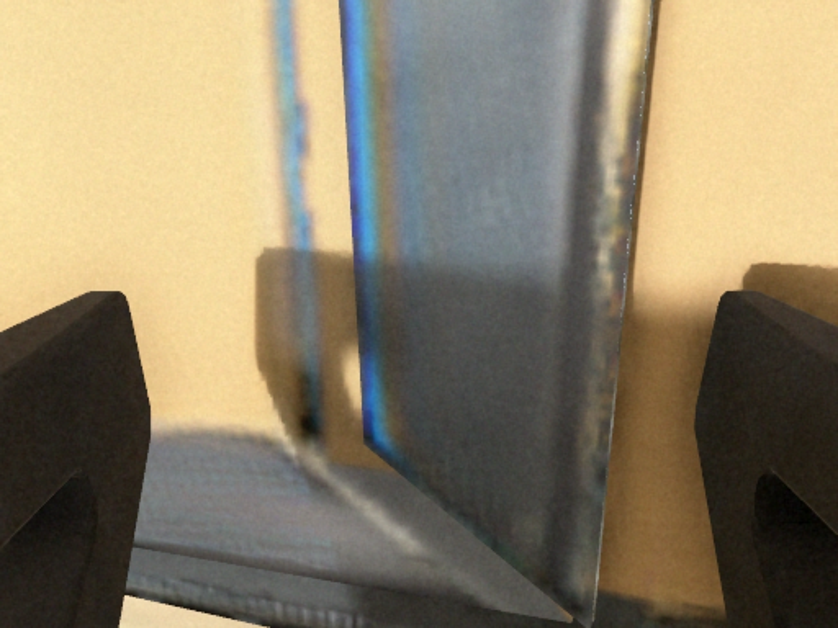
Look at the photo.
The gap from the gripper tips to the spot at [162, 164] is around 3.4 centimeters.
The off-center distance of the spot at [5, 20] from the gripper centerline is 4.0 centimeters left.
The remaining forward travel before the fingers are even with the spot at [478, 79] is 1.5 centimeters.
In camera coordinates, the spot at [5, 20] has a depth of 9.3 centimeters.
